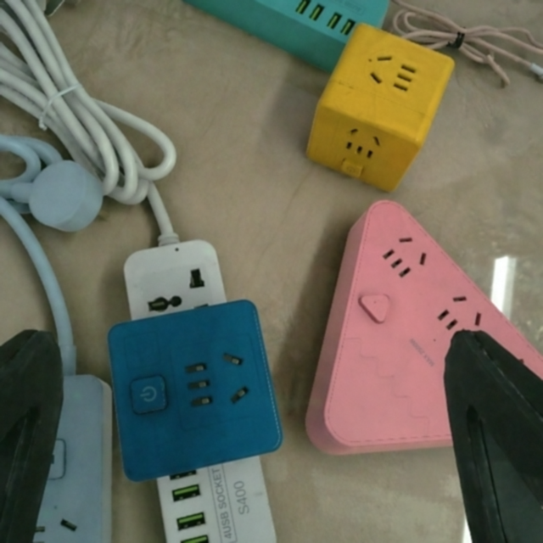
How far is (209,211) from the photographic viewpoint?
1.046 ft

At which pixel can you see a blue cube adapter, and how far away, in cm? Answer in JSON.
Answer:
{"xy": [175, 393], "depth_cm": 19.9}

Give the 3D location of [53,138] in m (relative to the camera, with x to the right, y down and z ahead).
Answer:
(-0.136, -0.083, 0.328)

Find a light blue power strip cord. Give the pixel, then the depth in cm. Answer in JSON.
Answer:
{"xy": [19, 228], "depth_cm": 28.6}

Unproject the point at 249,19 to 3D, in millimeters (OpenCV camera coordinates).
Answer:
(-14, -166, 345)

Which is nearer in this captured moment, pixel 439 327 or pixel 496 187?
pixel 439 327

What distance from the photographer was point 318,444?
0.836ft

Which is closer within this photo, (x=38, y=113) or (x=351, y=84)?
(x=351, y=84)

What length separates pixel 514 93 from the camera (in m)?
0.356

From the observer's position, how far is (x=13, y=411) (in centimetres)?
9.1

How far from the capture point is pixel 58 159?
0.305 m

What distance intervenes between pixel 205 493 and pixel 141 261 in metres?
0.119

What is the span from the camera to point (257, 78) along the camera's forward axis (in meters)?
0.348

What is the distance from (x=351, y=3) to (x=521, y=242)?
7.20 inches

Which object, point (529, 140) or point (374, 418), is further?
point (529, 140)

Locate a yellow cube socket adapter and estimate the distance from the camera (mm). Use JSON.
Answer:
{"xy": [392, 87], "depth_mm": 281}

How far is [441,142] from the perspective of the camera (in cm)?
34.2

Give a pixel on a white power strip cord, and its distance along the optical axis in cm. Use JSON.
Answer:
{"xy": [159, 213], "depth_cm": 30.3}

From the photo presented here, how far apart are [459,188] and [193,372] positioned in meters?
0.218

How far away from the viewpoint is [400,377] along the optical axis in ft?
0.831

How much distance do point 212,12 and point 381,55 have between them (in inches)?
5.34
